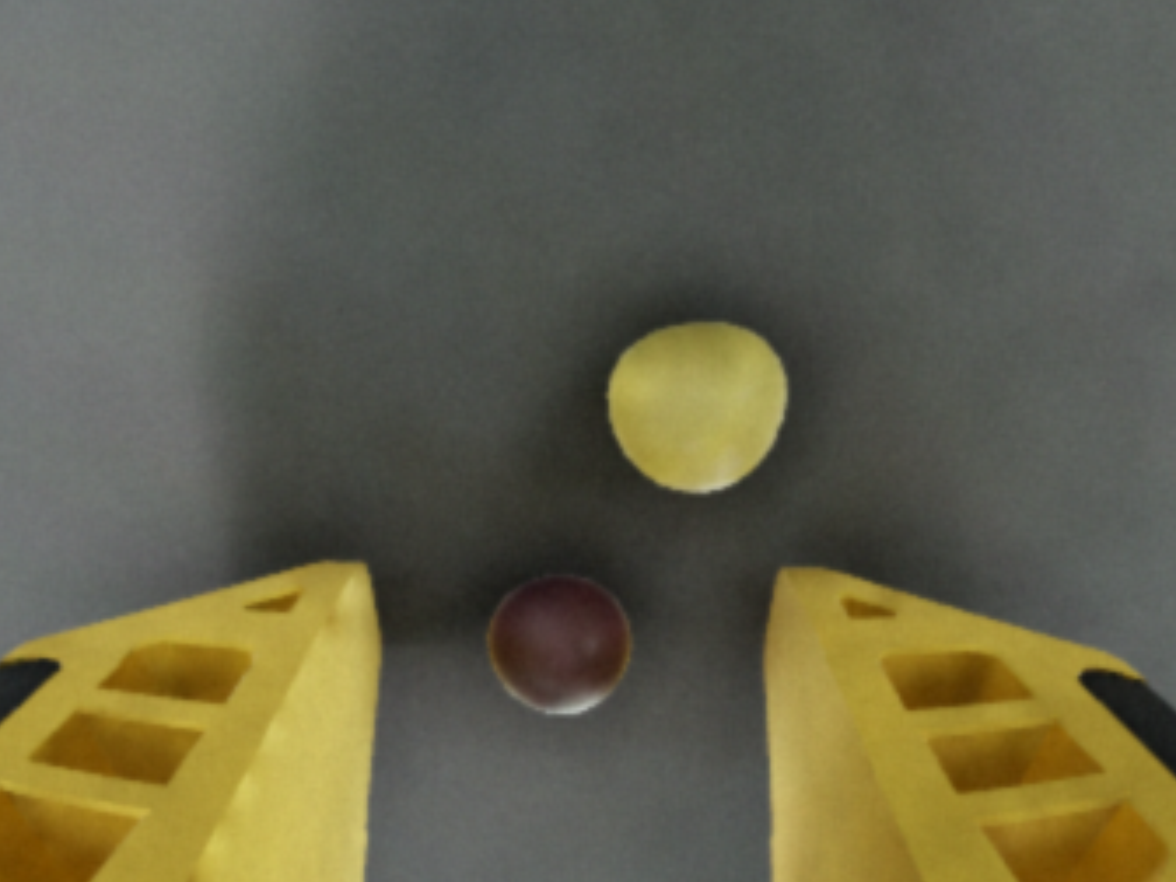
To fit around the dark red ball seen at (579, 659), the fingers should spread 1.4 cm.
